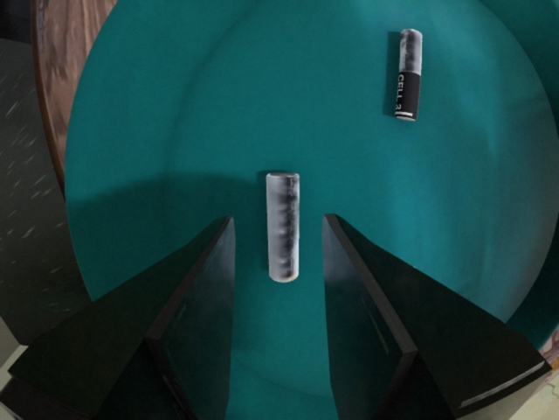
**how far left-right is the battery at [287, 199] relative to the hand**
0.3 cm to the right.

**What advance is still needed to bring the fingertips level with the battery at [287, 199]?**
1.3 cm.

**Please tell me if, in the camera image, the end effector must shift up or down to be aimed at the battery at [287, 199].**
Up.

